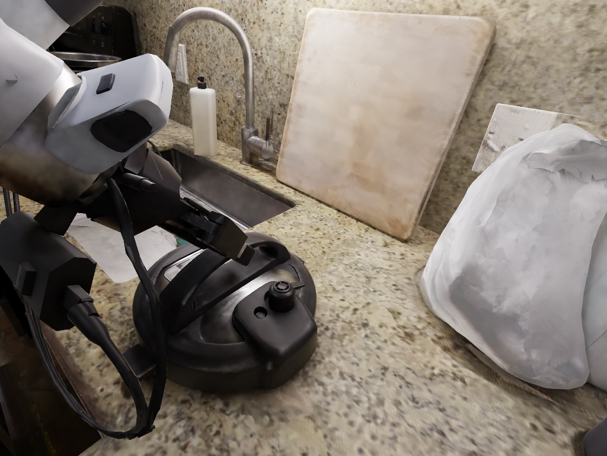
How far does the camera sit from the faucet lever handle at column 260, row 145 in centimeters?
78 cm
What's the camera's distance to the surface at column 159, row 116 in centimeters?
18 cm
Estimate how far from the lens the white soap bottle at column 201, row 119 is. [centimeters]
83 cm
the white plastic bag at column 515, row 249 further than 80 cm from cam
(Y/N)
N
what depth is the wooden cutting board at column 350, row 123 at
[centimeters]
62 cm
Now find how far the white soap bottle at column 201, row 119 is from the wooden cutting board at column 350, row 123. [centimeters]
44 cm
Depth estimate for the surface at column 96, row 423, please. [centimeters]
22 cm
